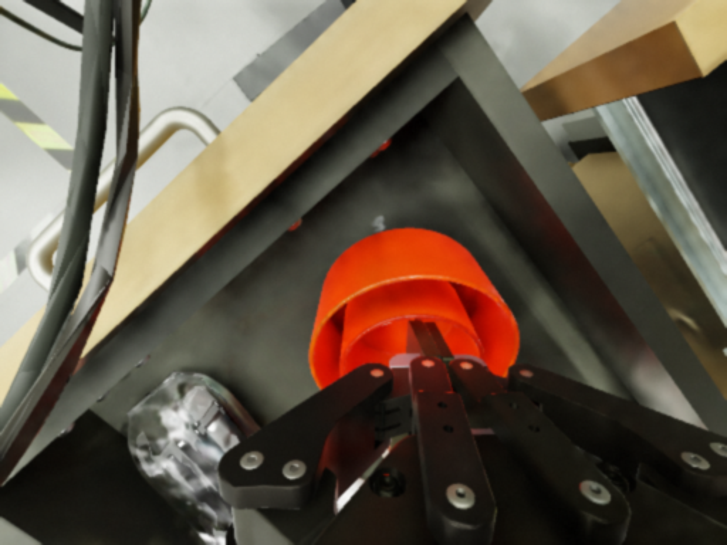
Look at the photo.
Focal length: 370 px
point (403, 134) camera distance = 0.187 m.
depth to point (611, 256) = 0.139 m.
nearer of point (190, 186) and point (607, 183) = Point (190, 186).
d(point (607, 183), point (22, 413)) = 0.786 m.
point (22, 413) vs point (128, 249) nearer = Point (22, 413).
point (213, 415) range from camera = 0.196 m.
